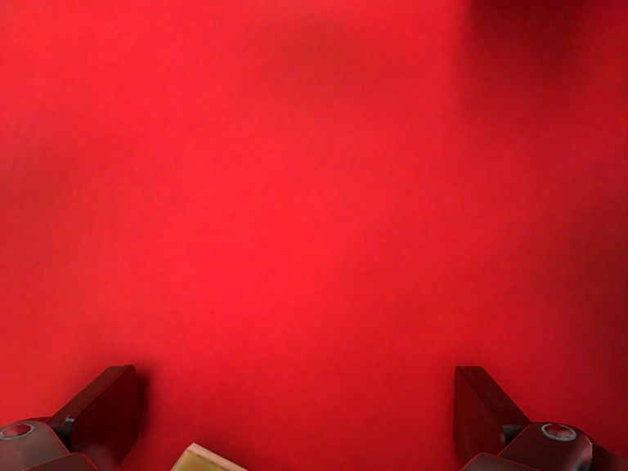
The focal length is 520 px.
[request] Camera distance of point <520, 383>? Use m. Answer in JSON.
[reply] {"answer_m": 0.149}
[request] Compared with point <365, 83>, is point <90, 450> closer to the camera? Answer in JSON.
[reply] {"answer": true}
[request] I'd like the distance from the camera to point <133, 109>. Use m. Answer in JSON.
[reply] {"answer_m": 0.165}
